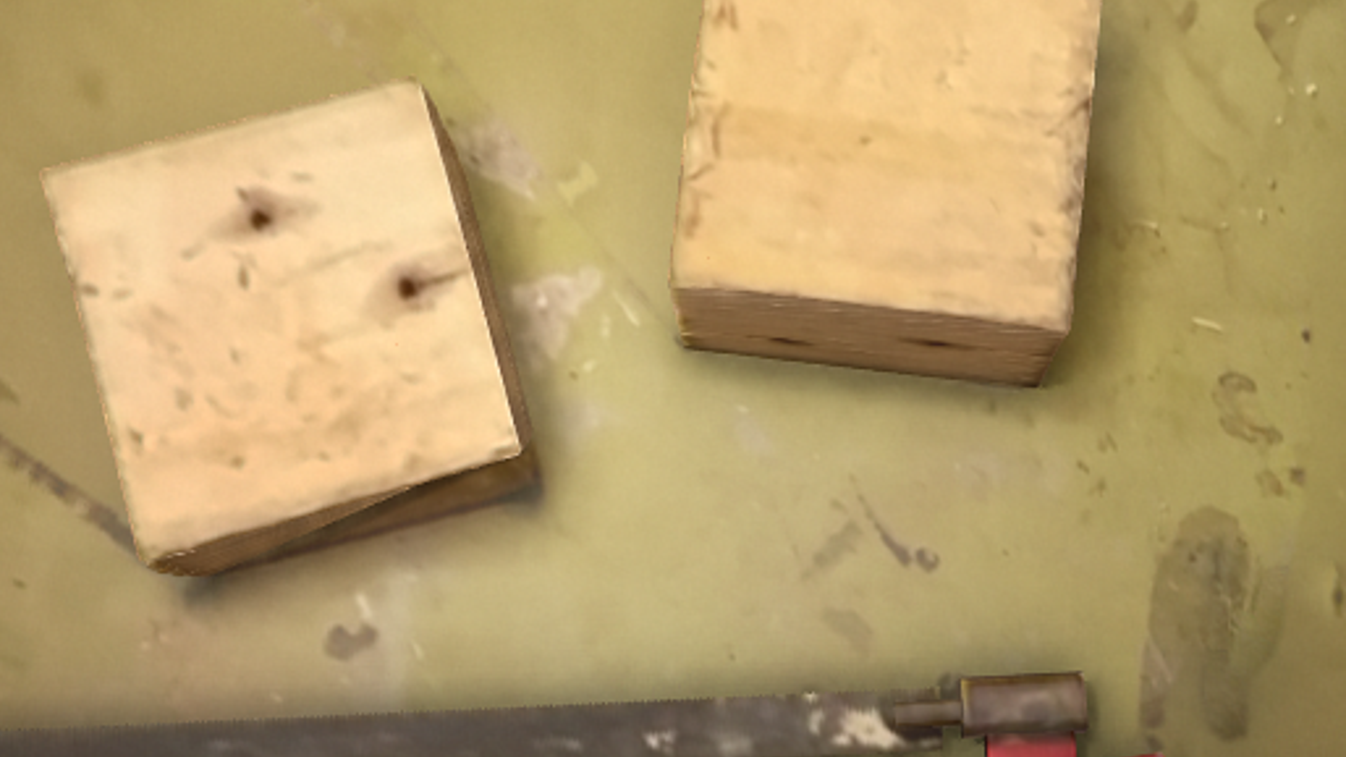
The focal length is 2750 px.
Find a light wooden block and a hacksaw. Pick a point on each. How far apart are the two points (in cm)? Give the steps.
Light wooden block: at (328, 370), depth ≈ 54.6 cm
Hacksaw: at (909, 721), depth ≈ 58.2 cm
Offset across the image ≈ 14.3 cm
Depth offset = 58.2 − 54.6 = 3.6 cm
Total distance = √(offset across the image² + depth offset²) = √(14.3² + 3.6²) = 14.7 cm
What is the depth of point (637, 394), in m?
0.618
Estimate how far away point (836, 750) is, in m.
0.584
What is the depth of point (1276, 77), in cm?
62.6
